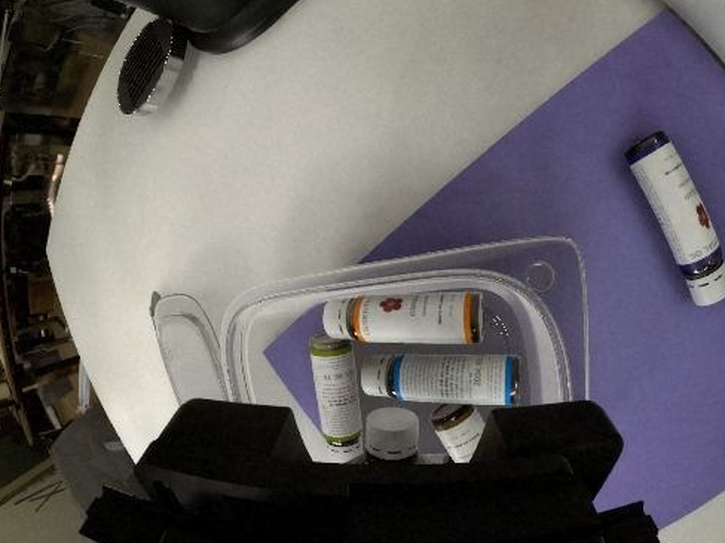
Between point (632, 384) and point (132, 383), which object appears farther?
point (132, 383)

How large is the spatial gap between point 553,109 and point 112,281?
43.1 cm

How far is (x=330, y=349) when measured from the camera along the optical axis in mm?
177

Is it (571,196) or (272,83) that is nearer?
(571,196)

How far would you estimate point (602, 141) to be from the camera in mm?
129

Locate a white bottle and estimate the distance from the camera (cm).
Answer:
[676, 190], 9.9 cm

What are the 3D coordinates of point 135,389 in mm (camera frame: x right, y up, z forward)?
(-271, -135, 340)

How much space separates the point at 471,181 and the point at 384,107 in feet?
0.207

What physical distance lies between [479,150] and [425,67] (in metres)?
0.055

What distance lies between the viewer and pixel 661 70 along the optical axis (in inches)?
4.22

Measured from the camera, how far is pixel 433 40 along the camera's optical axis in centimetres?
15.8

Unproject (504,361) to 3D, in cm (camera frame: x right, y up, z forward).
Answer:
(6.4, -4.0, 14.5)

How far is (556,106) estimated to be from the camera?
0.136 m

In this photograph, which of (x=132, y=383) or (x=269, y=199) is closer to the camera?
(x=269, y=199)

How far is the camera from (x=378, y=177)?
182 millimetres

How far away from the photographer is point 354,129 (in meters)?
0.184

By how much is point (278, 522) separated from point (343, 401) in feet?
0.477

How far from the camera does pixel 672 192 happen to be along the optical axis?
100mm
